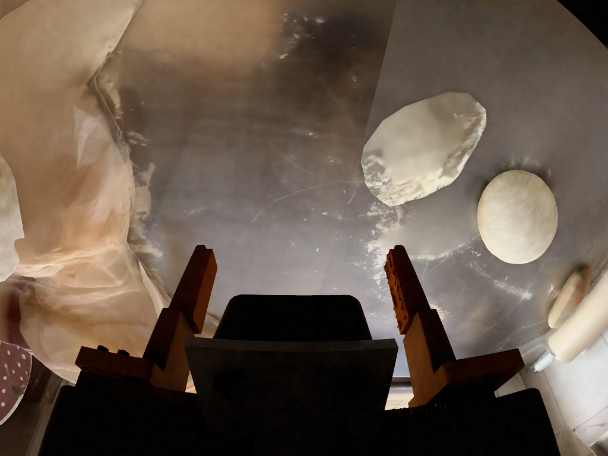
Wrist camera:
What's the z-distance of the folded oval dough at column 565, row 298 from the camera? Measure in metres.
=> Around 0.383 metres.
From where this photo was taken, how far away is the spot at column 581, row 274? Measure in metres.
=> Around 0.362 metres.
I wonder if the spot at column 329, row 304 is further away from the camera than the spot at column 89, row 321. (yes/no)
=> No.
How much distance separates the camera from the spot at column 156, row 328? Measure in metres.
=> Around 0.087 metres.
Give an estimate of the distance between the folded oval dough at column 565, row 298 and the spot at column 156, row 328. Measure in metres.
=> Around 0.592 metres.
I'm checking: the spot at column 451, row 162 further than 0.7 metres from the camera? (yes/no)
=> No.
Compute the depth of the spot at column 51, row 122 in camera coordinates. Measure in metres.
=> Around 0.196 metres.
